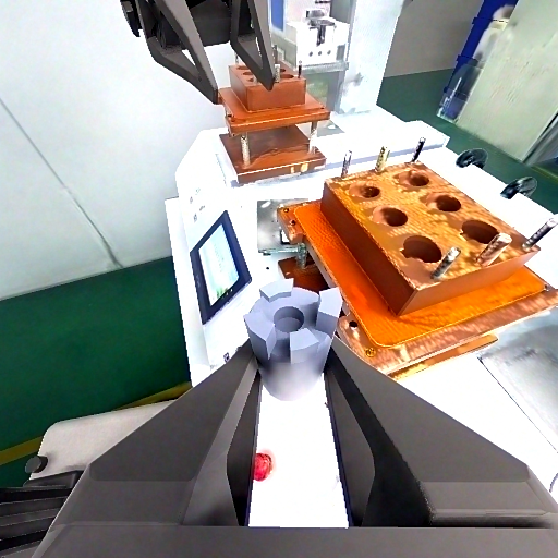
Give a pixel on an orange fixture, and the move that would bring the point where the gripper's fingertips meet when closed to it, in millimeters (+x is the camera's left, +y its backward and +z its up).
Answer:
(275,116), offset (13, -352, 329)

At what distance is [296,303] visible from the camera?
0.086 meters

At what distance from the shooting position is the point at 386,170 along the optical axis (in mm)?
261

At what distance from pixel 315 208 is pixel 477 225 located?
151 mm

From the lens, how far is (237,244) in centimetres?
47.4

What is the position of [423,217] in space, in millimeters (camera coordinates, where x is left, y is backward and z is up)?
(-123, -214, 52)

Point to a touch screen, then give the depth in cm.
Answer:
(225, 280), 46.7 cm

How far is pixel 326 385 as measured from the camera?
101 mm

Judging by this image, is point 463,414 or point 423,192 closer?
point 423,192

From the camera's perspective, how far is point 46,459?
72.0cm

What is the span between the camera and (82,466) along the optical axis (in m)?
0.716

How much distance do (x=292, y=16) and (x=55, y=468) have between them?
134.5 cm

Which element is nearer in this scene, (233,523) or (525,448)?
(233,523)

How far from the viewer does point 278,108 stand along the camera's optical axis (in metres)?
0.478

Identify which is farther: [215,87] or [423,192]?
[423,192]

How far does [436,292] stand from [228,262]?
1.189 ft

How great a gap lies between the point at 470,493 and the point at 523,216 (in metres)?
0.687

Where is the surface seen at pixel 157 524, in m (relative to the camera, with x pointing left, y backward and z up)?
(0.016, -0.033, -0.032)

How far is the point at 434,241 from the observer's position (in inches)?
7.78
